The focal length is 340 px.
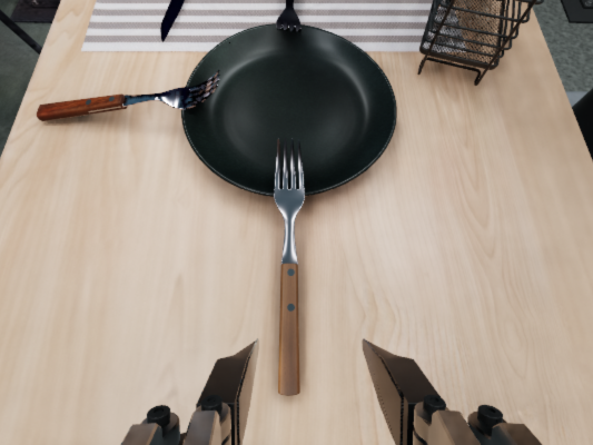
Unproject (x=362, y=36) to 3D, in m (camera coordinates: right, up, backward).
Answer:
(0.079, 0.224, -0.405)

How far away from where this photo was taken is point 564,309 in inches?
11.29

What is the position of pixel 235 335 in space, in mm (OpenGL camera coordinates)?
(-50, -92, -276)

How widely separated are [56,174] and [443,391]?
400 mm

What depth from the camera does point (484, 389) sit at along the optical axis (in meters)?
0.263

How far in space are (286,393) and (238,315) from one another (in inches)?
2.81

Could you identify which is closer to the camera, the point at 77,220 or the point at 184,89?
the point at 77,220

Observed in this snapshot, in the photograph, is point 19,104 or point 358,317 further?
point 19,104

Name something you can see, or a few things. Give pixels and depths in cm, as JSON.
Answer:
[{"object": "fork", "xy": [61, 111], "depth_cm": 34.0}, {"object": "knife", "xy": [171, 18], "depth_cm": 40.9}, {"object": "wooden handled utensil", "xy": [290, 337], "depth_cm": 25.9}, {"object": "wire cutlery basket", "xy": [512, 19], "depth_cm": 30.5}]

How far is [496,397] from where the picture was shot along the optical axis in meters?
0.261

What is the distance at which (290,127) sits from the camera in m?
0.343

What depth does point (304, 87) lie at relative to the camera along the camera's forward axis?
0.364 m

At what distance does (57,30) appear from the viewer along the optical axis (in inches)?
15.98

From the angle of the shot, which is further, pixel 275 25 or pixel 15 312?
pixel 275 25

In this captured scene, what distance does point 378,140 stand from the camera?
323mm

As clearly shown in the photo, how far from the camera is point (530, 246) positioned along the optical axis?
1.010 feet

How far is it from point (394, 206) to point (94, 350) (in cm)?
28.7

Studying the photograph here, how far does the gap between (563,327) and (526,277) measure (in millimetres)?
46
